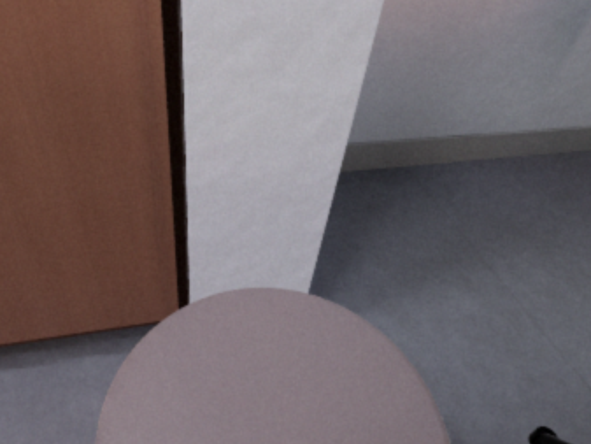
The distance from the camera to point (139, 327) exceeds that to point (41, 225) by 25.3 centimetres.
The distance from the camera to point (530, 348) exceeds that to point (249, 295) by 42.5 centimetres.
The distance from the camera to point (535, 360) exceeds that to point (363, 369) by 44.8 centimetres.
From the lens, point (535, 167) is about 132.5 centimetres away.
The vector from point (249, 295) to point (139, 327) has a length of 40.5 centimetres.
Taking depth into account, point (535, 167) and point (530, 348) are 64.7 centimetres apart.
